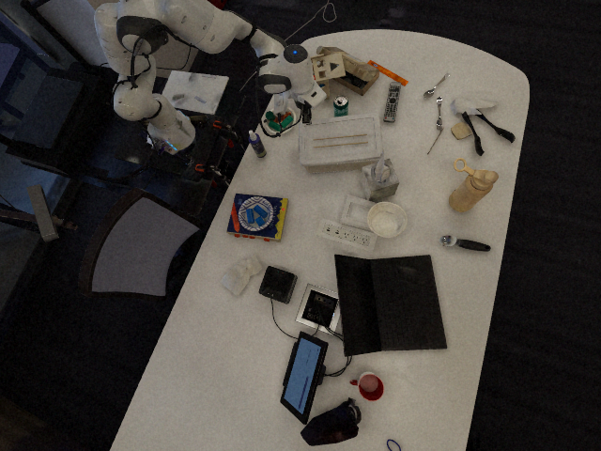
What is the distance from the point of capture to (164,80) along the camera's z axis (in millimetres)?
1572

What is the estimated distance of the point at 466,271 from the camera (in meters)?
1.32

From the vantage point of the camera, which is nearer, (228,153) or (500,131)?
(500,131)

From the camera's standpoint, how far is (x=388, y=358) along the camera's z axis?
49.85 inches

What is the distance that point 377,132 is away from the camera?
4.496ft

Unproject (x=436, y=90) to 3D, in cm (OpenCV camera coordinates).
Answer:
(60.2, -60.3, 154.5)

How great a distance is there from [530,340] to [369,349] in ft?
4.00

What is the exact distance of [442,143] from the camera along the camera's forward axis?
147.3 centimetres

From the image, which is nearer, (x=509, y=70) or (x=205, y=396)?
(x=205, y=396)

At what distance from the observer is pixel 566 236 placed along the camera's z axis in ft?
6.65

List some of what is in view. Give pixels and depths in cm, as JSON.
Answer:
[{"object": "grey tissue box", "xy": [376, 186], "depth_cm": 131.9}, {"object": "white rectangular panel", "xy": [187, 98], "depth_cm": 151.7}, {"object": "chair", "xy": [133, 270], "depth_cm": 140.0}, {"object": "white container lid", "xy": [331, 126], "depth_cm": 141.1}]

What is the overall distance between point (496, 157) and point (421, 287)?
62.9cm

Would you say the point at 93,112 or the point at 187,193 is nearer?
the point at 187,193

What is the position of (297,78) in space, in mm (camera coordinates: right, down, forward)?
(-12, -448, 1022)

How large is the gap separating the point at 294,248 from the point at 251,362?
0.49m

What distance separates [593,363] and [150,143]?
2.45 m

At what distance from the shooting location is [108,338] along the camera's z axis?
2.17 meters

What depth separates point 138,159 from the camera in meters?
1.46
